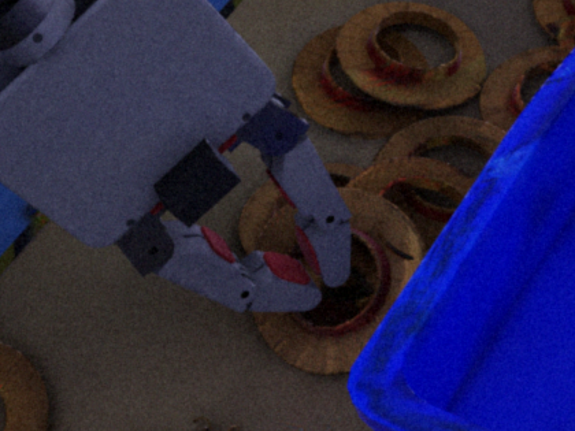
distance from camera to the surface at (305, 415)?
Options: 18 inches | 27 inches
27 inches
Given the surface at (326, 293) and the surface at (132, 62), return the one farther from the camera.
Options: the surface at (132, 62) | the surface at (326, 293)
the surface at (326, 293)
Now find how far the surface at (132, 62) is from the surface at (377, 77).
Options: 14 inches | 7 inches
14 inches
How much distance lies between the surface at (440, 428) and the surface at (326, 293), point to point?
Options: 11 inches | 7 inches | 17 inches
11 inches
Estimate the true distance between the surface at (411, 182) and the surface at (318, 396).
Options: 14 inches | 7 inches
7 inches
